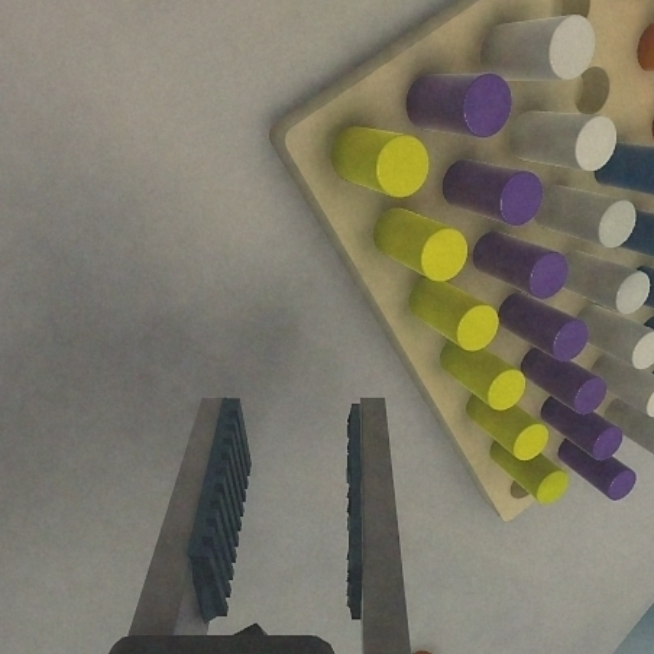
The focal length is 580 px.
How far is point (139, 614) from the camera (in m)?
0.10
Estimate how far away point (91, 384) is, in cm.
17.4
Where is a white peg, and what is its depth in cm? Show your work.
Position in the image: (606, 214)
Edges: (580, 238), (591, 192)
Size in pixels = sqrt((591 - 580)^2 + (238 - 192)^2) = 47 px
Physical size: about 1.4 cm
Distance from the camera = focal length * physical size / size in pixels = 580 * 1.4 / 47 = 17.3 cm
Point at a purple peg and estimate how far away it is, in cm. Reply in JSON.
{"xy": [455, 107], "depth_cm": 14.1}
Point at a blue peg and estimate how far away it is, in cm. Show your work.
Position in the image: (644, 170)
Edges: (642, 193), (652, 146)
Size in pixels = sqrt((652 - 642)^2 + (193 - 146)^2) = 48 px
Physical size: about 1.4 cm
Distance from the camera = focal length * physical size / size in pixels = 580 * 1.4 / 48 = 16.9 cm
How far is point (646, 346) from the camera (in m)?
0.20
